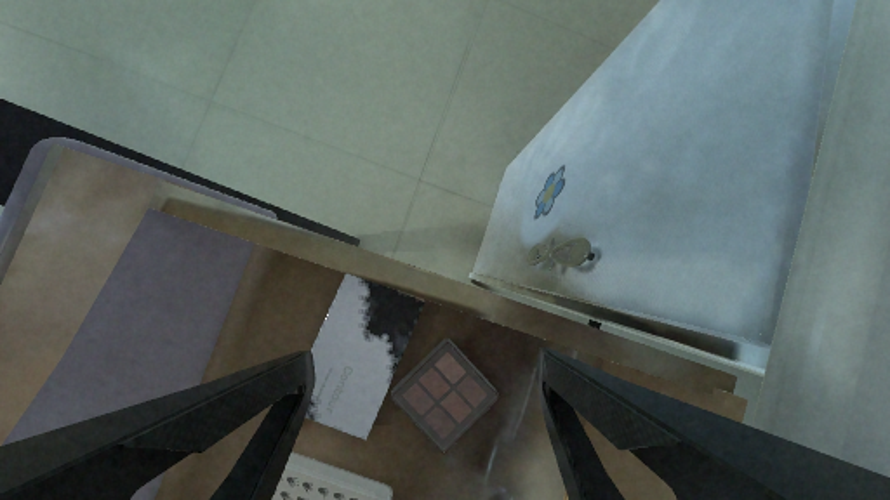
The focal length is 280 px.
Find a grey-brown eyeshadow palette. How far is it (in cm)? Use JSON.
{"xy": [442, 394], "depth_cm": 20.0}
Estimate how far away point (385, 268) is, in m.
0.13
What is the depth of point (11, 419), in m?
0.10
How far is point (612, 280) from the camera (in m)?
0.19
